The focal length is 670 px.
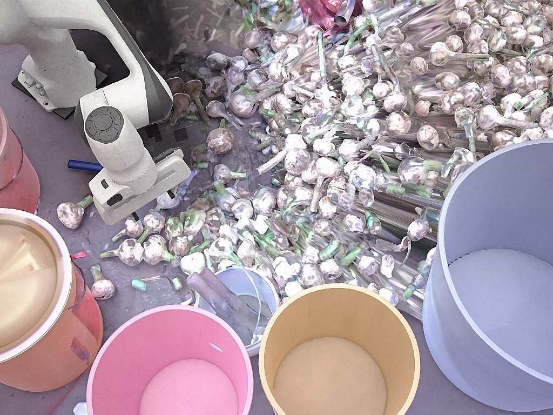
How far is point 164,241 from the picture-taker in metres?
1.571

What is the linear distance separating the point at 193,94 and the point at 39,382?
82.2 cm

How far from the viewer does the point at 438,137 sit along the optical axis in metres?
1.447

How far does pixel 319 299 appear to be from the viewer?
4.145 feet

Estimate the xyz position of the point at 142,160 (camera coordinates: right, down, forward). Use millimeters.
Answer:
(-248, -87, 1235)

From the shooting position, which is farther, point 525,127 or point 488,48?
point 488,48

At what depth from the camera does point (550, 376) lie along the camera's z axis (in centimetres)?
145.4

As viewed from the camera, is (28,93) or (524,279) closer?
(524,279)

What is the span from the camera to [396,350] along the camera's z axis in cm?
128.8

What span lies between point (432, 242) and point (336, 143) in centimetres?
32.3

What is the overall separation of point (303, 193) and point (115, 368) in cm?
54.8

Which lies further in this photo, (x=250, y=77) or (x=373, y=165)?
(x=250, y=77)

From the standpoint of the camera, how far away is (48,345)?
1.241m

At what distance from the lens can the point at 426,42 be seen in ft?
4.937

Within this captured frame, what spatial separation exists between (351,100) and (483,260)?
500mm

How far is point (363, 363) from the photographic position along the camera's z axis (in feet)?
4.837

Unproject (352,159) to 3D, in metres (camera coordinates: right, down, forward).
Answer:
(0.167, -0.106, 1.455)
